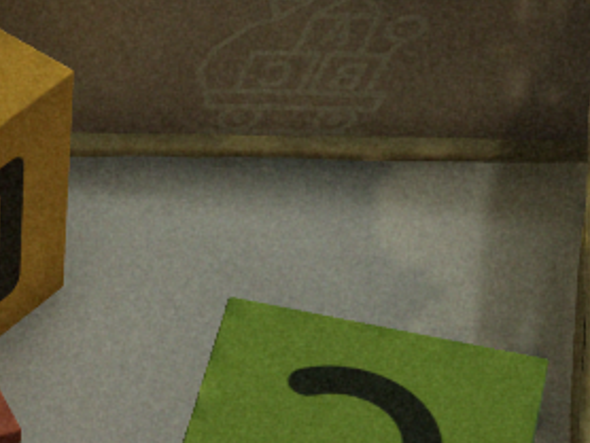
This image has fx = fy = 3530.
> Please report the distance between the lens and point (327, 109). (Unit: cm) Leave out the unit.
62.9
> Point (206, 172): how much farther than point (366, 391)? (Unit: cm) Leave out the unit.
10.6
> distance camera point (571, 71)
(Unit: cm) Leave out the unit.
62.3
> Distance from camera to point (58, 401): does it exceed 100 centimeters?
no
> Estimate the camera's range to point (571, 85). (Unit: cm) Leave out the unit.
62.5
